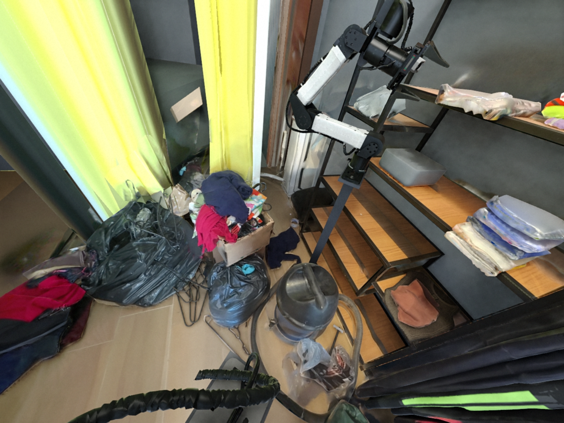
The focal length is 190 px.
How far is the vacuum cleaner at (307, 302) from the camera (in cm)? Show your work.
Real size ~ 28.7 cm
Endpoints: (276, 295), (336, 310)
Size in the image = sqrt((336 - 276)**2 + (310 - 295)**2) = 62 px
Distance from the camera = focal length * real size / size in the image = 190 * 28.7 / 62 = 88.0 cm
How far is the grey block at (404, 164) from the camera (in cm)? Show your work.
Real size ~ 23.4 cm
Endpoints: (384, 152), (435, 183)
Size in the image = sqrt((435 - 384)**2 + (183 - 152)**2) = 60 px
Distance from the camera = focal length * real size / size in the image = 190 * 23.4 / 60 = 74.1 cm
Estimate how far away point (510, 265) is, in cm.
45.2
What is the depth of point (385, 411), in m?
0.93
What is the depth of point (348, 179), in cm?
66.7
